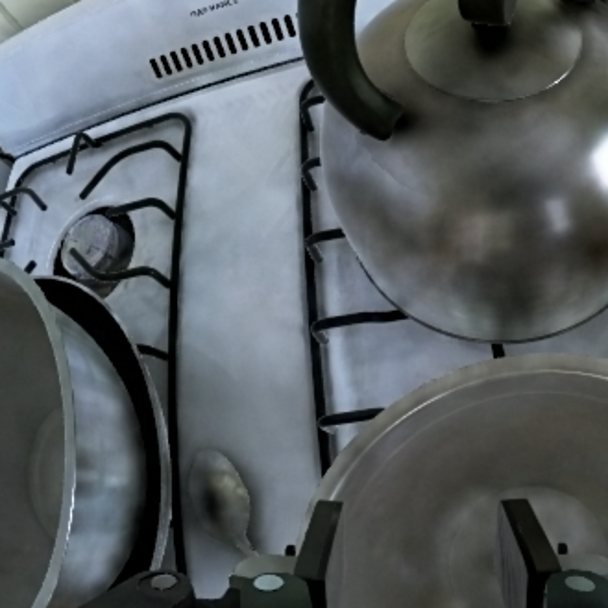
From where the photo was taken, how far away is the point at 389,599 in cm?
22.9

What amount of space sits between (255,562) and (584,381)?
0.450 feet

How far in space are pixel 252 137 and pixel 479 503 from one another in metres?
0.319

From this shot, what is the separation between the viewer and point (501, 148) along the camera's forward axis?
17.6 cm

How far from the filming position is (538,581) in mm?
85

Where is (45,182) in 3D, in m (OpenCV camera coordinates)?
(-0.286, -0.123, 0.533)

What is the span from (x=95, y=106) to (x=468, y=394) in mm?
452

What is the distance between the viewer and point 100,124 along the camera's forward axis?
19.92 inches

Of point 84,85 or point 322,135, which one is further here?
point 84,85

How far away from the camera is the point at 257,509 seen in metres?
0.321

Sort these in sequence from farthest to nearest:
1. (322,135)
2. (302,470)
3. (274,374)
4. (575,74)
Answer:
(274,374) → (302,470) → (322,135) → (575,74)

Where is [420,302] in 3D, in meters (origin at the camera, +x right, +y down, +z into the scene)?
(0.055, -0.001, 0.250)

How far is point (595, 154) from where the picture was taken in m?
0.170

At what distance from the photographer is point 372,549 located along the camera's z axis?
0.231 m

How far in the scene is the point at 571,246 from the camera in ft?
0.613

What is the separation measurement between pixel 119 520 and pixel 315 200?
10.09 inches

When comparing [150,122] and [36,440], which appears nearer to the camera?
[36,440]
